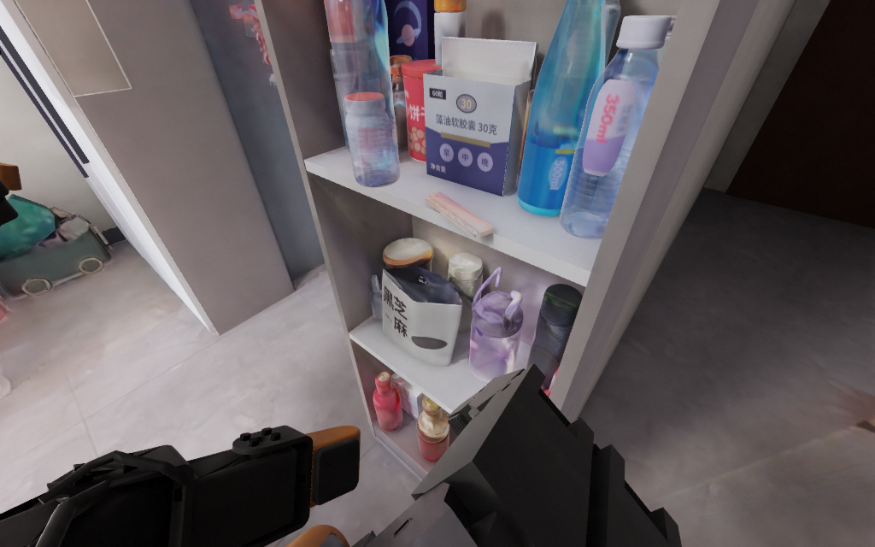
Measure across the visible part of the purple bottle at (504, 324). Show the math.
Actual span ≈ 8.7 cm
Edges: (471, 323), (522, 326)
Apparent span = sqrt((522 - 471)^2 + (326 - 323)^2) = 51 px
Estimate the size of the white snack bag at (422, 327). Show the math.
Actual span ≈ 18.9 cm
Edges: (422, 268), (422, 361)
Apparent span = 361 - 268 = 93 px
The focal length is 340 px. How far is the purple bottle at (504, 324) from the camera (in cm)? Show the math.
Depth = focal length * actual span / apparent span = 340 * 8.7 / 51 = 58.0 cm
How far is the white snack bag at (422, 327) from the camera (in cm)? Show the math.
Depth = focal length * actual span / apparent span = 340 * 18.9 / 93 = 69.1 cm
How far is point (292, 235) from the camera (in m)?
1.565
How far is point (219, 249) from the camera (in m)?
1.259
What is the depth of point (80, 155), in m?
1.152
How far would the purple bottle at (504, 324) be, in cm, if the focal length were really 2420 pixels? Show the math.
Depth = focal length * actual span / apparent span = 2420 * 8.7 / 51 = 412.8 cm
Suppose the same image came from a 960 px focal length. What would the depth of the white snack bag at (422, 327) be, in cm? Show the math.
Depth = focal length * actual span / apparent span = 960 * 18.9 / 93 = 195.1 cm
